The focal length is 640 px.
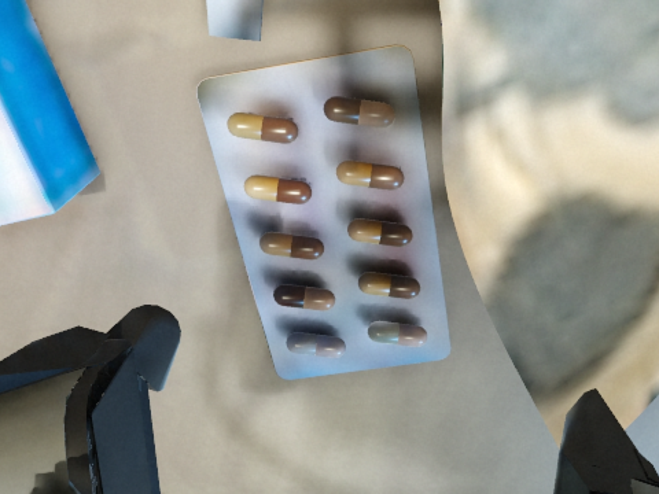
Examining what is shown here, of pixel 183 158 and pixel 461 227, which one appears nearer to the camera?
pixel 461 227

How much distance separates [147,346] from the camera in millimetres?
100

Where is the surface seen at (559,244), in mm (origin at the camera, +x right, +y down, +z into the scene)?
(52, 0, 142)

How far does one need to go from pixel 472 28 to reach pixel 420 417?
0.133 m

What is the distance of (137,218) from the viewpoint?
181 millimetres

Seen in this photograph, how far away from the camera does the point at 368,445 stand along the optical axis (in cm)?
21.5

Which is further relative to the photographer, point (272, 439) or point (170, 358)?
point (272, 439)

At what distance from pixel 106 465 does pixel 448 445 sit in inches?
5.83

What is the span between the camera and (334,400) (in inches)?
8.14

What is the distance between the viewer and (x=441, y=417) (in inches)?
8.20

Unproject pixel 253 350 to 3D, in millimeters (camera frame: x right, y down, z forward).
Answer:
(-24, 32, 199)

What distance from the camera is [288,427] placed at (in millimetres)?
213

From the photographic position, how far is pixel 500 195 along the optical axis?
13.6 centimetres

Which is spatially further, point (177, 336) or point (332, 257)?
point (332, 257)

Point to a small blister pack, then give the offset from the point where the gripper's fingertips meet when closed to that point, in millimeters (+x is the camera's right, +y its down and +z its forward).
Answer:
(316, 233), offset (-11, -38, 49)

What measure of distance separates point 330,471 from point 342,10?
0.495 ft

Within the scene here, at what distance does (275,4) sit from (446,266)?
8.4cm

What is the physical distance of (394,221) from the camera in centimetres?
17.5
